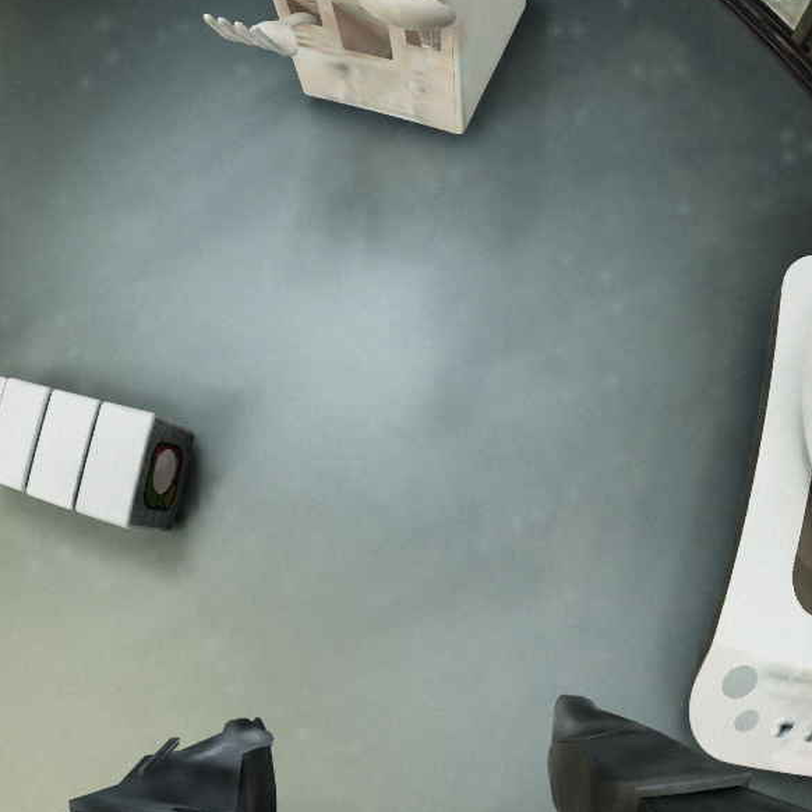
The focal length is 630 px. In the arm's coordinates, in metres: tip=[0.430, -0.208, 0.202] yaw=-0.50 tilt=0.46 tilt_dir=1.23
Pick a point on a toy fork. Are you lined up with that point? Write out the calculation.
Toy fork: pixel (276, 34)
Spot straight below the gripper: (435, 623)
Gap right in the image ≈ -0.047 m
Gap up in the image ≈ 0.188 m
Image right, in the arm's axes = (cos(yaw), sin(yaw)) = (cos(-0.50), sin(-0.50)) = (0.878, -0.479)
Image up, in the arm's axes = (-sin(yaw), cos(yaw)) = (0.479, 0.878)
Move = gap right × image right + gap up × image up = -0.047 × (0.878, -0.479) + 0.188 × (0.479, 0.878) = (0.049, 0.188) m
New position = tip + move = (0.430, -0.208) + (0.049, 0.188) = (0.479, -0.020) m
Length of the move = √(0.049² + 0.188²) = 0.194 m
Lined up (within 0.02 m)? 0.194 ≥ 0.02, so no
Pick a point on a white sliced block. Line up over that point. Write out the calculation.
White sliced block: pixel (16, 448)
Spot straight below the gripper: (435, 623)
Gap right in the image ≈ -0.142 m
Gap up in the image ≈ 0.054 m
Image right, in the arm's axes = (cos(yaw), sin(yaw)) = (cos(-0.50), sin(-0.50)) = (0.878, -0.479)
Image up, in the arm's axes = (-sin(yaw), cos(yaw)) = (0.479, 0.878)
Move = gap right × image right + gap up × image up = -0.142 × (0.878, -0.479) + 0.054 × (0.479, 0.878) = (-0.099, 0.115) m
New position = tip + move = (0.430, -0.208) + (-0.099, 0.115) = (0.331, -0.093) m
Length of the move = √((-0.099)² + 0.115²) = 0.152 m
Lined up to begin with (within 0.02 m)? 0.152 ≥ 0.02, so no
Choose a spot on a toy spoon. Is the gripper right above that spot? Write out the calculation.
Toy spoon: pixel (429, 16)
Spot straight below the gripper: (435, 623)
Gap right in the image ≈ 0.005 m
Gap up in the image ≈ 0.168 m
Image right, in the arm's axes = (cos(yaw), sin(yaw)) = (cos(-0.50), sin(-0.50)) = (0.878, -0.479)
Image up, in the arm's axes = (-sin(yaw), cos(yaw)) = (0.479, 0.878)
Move = gap right × image right + gap up × image up = 0.005 × (0.878, -0.479) + 0.168 × (0.479, 0.878) = (0.085, 0.145) m
New position = tip + move = (0.430, -0.208) + (0.085, 0.145) = (0.515, -0.063) m
Length of the move = √(0.085² + 0.145²) = 0.168 m
Lined up (within 0.02 m)? 0.168 ≥ 0.02, so no
